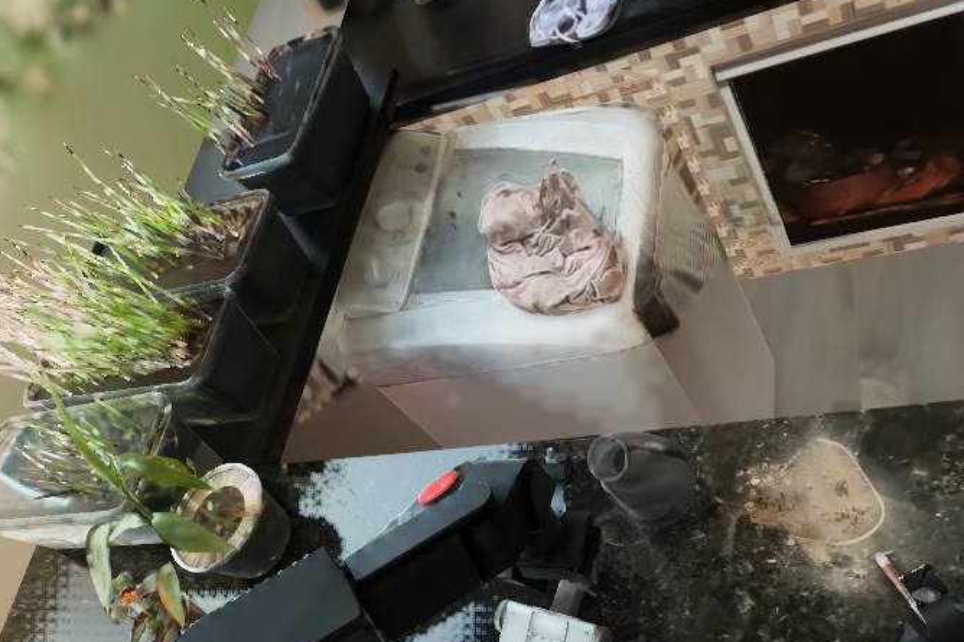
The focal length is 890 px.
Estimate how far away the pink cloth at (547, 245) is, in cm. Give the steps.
Physical size ≈ 19.8 cm
Opposite edges: (489, 260), (606, 231)
Size in pixels = √((606 - 489)² + (260 - 231)²) = 121 px
Distance from the camera = focal length × physical size / size in pixels = 890 × 19.8 / 121 = 145.6 cm
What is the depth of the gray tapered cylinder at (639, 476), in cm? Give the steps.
Physical size ≈ 9.5 cm
Opposite edges: (610, 497), (682, 447)
Size in pixels = √((682 - 610)² + (497 - 447)²) = 88 px
Distance from the camera = focal length × physical size / size in pixels = 890 × 9.5 / 88 = 96.1 cm
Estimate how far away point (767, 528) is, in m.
0.922
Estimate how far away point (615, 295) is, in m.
1.383
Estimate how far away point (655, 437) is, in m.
0.905
